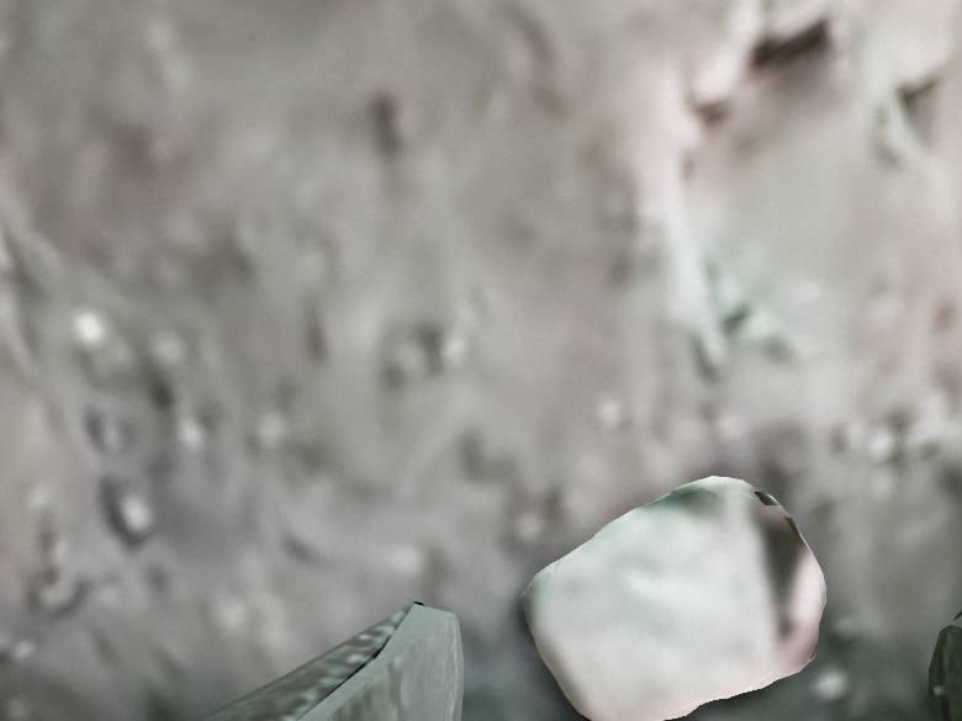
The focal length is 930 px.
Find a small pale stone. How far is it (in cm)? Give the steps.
Location: (650, 619)
Opposite edges: (550, 671), (808, 546)
Apparent size = √((808 − 550)² + (671 − 546)²) = 287 px
True size ≈ 3.1 cm
Distance from the camera = focal length × true size / apparent size = 930 × 3.1 / 287 = 10.0 cm
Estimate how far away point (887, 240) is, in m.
0.106
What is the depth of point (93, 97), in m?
0.103
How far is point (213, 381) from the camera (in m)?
0.105
